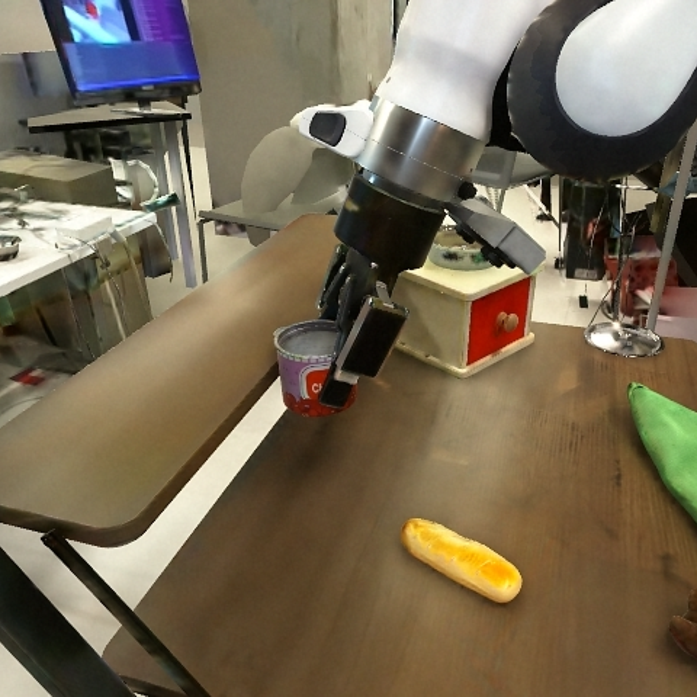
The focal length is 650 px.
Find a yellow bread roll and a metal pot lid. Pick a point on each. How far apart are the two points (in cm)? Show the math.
Yellow bread roll: at (503, 580), depth: about 46.4 cm
Metal pot lid: at (626, 340), depth: about 83.2 cm
Difference in the image plane: about 29.7 cm
Depth difference = 83.2 - 46.4 = 36.8 cm
Total distance = sqrt(difference in the image plane^2 + depth difference^2) = sqrt(29.7^2 + 36.8^2) = 47.3 cm
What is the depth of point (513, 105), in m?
0.35
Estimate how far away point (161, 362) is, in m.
0.53
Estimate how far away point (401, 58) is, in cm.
42.9
